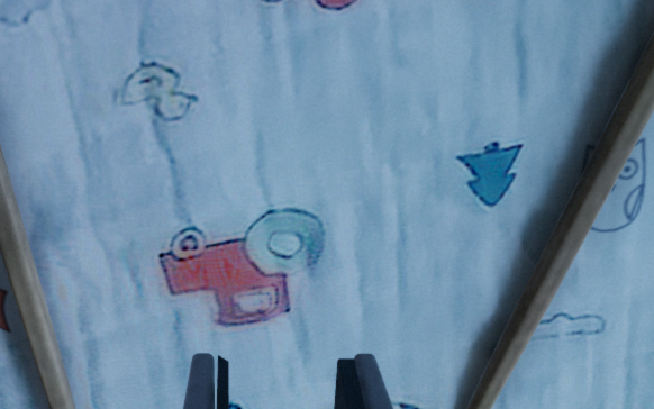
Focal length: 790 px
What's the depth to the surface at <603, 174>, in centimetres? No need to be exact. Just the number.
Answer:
21
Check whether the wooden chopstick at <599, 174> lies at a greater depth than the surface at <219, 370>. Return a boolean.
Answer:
true
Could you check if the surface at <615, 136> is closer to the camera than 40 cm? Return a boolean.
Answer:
true
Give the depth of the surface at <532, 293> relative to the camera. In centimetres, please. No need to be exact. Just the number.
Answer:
22
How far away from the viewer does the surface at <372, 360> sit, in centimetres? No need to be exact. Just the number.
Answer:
15
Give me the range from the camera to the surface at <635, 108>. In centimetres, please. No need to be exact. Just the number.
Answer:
20
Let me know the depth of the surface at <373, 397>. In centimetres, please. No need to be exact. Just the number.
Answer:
14
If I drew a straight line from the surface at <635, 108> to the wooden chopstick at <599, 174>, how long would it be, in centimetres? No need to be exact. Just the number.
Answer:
2
